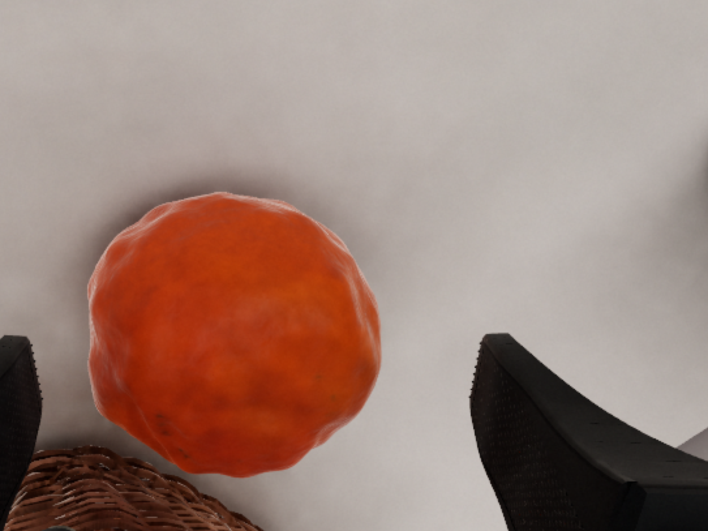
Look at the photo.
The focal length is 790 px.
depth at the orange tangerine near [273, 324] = 16.7 centimetres.
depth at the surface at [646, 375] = 34.7 centimetres.
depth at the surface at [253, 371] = 16.9 centimetres.
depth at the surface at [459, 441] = 33.2 centimetres.
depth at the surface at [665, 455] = 12.7 centimetres.
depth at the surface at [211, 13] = 17.7 centimetres.
